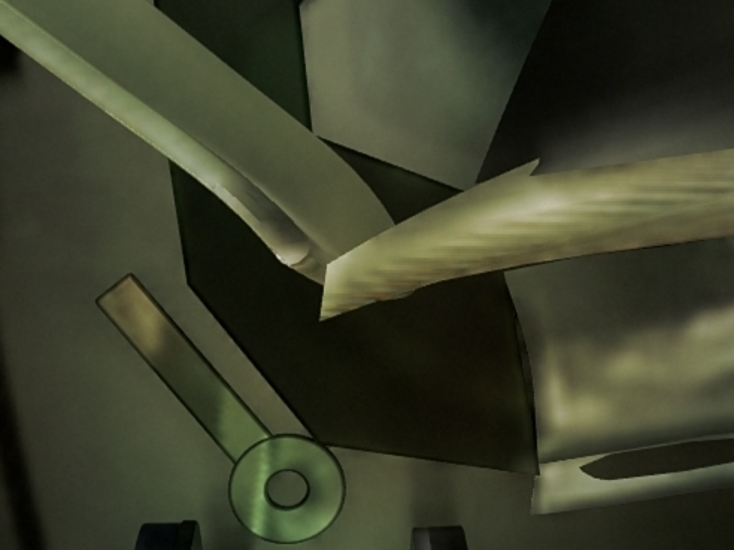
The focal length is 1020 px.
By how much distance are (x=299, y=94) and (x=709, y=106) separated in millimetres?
122

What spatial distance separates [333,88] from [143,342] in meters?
0.052

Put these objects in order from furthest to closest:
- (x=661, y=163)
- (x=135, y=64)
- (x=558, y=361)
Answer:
(x=558, y=361) → (x=135, y=64) → (x=661, y=163)

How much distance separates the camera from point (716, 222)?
75mm

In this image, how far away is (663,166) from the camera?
62mm

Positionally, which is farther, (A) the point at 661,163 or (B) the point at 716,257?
(B) the point at 716,257

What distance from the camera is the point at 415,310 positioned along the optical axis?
16.7 cm

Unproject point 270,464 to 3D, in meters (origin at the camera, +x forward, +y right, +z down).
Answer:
(0.169, -0.016, 0.031)

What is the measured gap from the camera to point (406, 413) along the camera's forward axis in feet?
0.550

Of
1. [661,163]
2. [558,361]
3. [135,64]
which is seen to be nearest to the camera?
[661,163]

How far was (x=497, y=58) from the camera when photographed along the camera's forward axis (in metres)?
0.171

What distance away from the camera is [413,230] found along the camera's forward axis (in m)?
0.065

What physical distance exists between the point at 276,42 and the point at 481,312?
55mm

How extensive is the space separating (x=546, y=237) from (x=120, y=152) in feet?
0.381

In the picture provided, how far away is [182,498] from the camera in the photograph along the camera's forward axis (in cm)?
17.1

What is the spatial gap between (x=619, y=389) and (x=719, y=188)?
4.36 inches

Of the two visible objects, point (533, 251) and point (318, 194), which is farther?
point (318, 194)

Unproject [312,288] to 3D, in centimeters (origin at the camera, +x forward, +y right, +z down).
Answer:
(16.6, -0.9, 0.2)

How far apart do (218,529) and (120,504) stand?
0.056 feet

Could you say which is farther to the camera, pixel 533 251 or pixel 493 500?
pixel 493 500

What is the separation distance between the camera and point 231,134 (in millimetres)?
86

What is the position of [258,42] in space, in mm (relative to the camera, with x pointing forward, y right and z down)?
(163, -17, -37)

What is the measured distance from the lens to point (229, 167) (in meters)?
0.073
